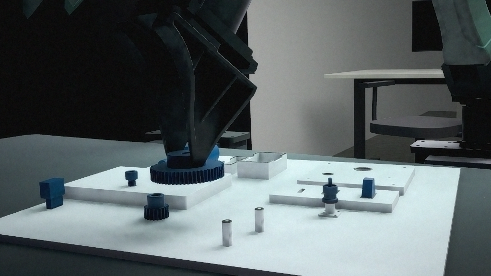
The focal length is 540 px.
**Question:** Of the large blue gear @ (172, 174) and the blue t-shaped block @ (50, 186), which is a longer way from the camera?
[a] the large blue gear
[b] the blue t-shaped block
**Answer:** [b]

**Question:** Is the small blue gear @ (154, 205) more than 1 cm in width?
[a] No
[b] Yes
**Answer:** [b]

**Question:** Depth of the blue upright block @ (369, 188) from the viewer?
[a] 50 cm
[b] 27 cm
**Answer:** [a]

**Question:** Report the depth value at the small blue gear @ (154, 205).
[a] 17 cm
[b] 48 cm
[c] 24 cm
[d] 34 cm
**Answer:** [b]

